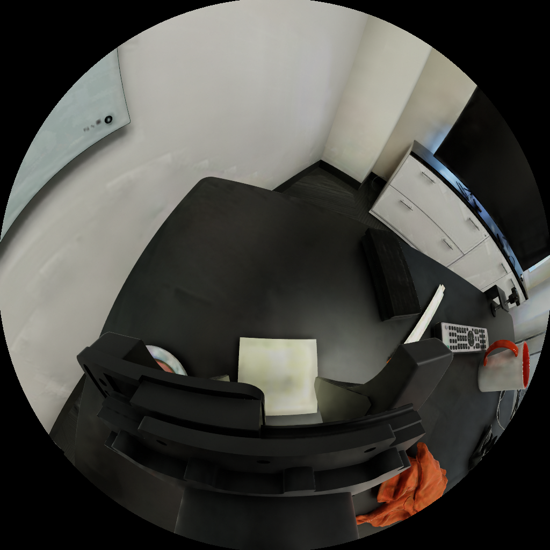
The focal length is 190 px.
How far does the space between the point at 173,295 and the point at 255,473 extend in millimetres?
203

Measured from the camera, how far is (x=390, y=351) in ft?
0.643

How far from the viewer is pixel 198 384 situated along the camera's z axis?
0.113ft

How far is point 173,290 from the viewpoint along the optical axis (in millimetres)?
197

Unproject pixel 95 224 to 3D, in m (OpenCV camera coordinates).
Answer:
(-0.593, -0.166, 0.416)

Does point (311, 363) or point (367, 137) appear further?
point (367, 137)

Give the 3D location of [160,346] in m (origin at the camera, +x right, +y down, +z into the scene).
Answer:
(-0.122, 0.076, 0.168)

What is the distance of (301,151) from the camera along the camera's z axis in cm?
126.2

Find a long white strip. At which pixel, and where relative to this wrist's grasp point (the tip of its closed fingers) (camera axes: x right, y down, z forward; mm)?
(412, 338), offset (187, -3, 58)

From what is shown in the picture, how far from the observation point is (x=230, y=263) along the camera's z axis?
22.2 cm

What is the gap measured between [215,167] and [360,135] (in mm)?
1335

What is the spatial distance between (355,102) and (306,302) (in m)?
1.771

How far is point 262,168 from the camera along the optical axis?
104.7cm

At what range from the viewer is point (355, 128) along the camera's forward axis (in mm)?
1204

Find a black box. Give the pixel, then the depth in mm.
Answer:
(395, 308), 192 mm

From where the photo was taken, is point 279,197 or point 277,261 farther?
point 279,197

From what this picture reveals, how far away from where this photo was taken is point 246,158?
0.869 meters

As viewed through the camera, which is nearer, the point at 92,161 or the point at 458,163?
the point at 92,161

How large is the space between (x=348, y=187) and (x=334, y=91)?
3.156 ft
